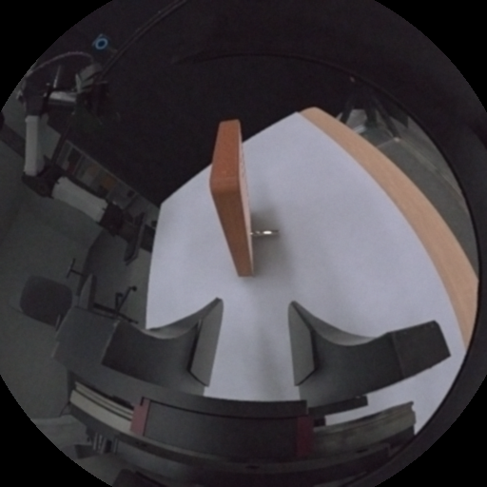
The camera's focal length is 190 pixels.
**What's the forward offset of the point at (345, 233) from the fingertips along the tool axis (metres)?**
0.103

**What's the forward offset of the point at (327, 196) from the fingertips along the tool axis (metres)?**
0.168

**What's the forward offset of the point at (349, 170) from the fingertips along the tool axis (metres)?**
0.195

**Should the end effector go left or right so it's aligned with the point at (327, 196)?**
right

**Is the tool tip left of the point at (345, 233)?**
Yes

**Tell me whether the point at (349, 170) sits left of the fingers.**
No

